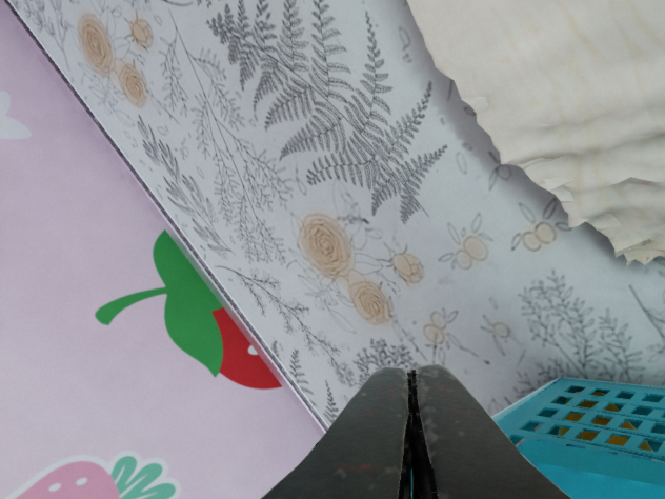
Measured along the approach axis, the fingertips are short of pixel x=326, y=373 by 24 centimetres.
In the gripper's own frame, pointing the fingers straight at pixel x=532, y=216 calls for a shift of 5 centimetres right and 4 centimetres down.
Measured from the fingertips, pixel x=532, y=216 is 18 centimetres away.
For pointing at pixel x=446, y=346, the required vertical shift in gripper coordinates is down.
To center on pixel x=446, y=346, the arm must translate right.
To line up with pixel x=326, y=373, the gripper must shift left.
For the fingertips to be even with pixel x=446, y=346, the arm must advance 19 centimetres.
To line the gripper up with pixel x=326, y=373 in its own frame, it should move 5 centimetres left and 18 centimetres down.
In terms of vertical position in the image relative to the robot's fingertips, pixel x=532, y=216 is further up.
